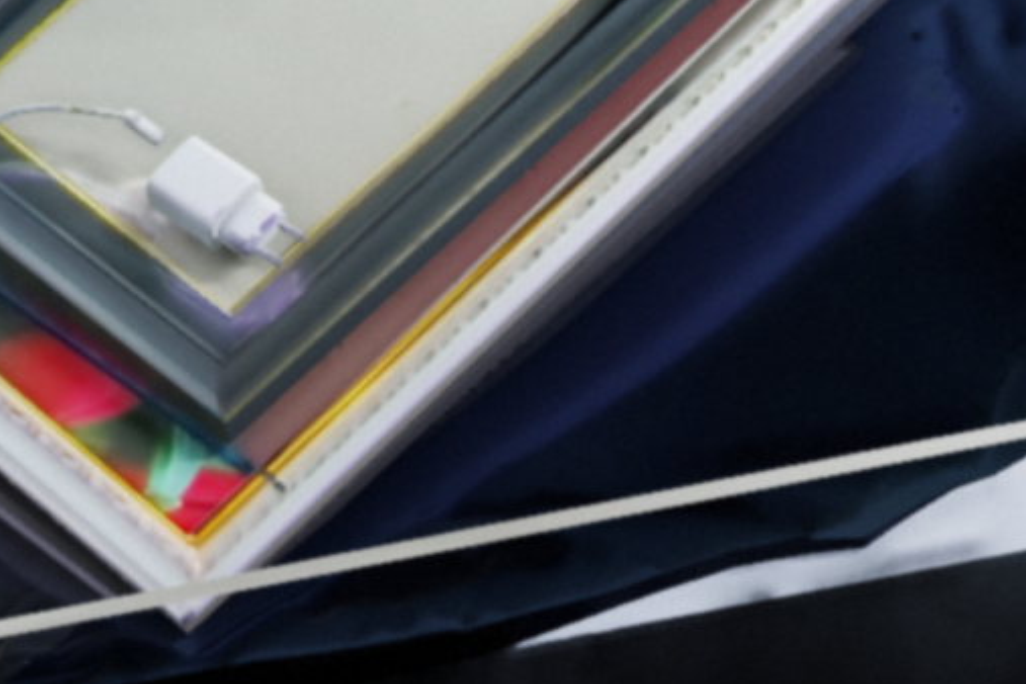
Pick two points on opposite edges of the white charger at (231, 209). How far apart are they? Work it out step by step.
Physical span: about 7.0 cm
Endpoints: (162, 163), (272, 237)
Apparent span = sqrt((272 - 162)^2 + (237 - 163)^2) = 133 px
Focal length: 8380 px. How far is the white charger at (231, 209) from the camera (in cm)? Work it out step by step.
Distance = focal length * physical span / apparent span = 8380 * 7.0 / 133 = 441.1 cm
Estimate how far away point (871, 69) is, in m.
4.44
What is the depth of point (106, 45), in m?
4.46
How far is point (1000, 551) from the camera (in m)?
4.26
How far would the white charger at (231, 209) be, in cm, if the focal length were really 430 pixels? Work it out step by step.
Distance = focal length * physical span / apparent span = 430 * 7.0 / 133 = 22.6 cm
